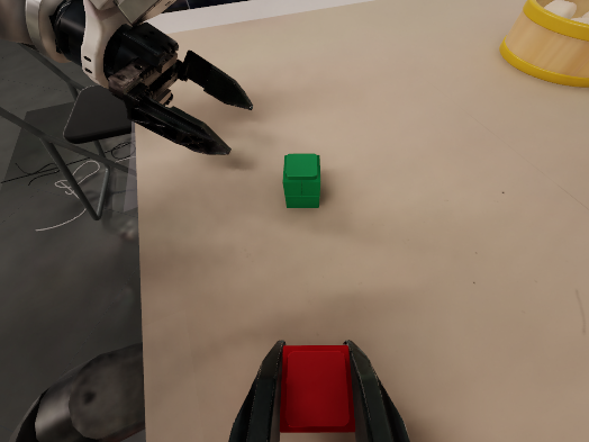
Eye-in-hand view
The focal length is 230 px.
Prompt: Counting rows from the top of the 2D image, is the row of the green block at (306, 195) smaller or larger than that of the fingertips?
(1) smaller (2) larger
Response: (1)

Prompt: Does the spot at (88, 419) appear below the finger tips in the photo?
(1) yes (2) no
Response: (1)

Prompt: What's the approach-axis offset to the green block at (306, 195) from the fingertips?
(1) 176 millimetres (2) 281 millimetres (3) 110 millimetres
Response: (3)

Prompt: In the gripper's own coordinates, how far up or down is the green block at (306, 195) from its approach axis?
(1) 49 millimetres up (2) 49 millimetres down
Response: (1)

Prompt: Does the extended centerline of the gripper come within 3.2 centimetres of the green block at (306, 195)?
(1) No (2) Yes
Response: (1)

